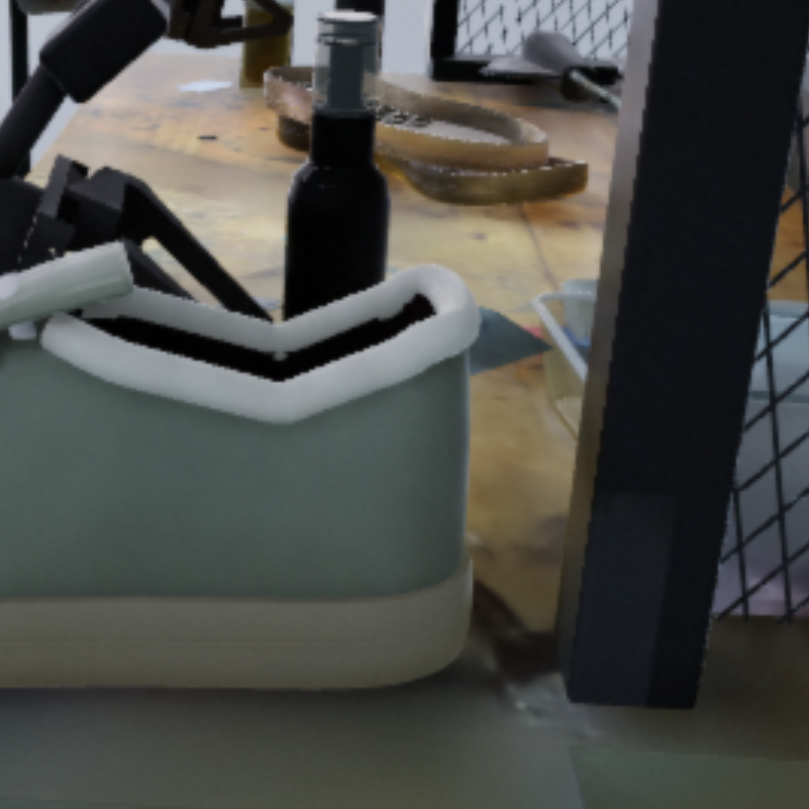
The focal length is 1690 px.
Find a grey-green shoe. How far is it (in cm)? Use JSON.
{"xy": [7, 480], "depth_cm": 44.0}
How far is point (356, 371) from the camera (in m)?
0.435
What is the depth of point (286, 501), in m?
0.445
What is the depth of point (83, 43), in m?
0.559
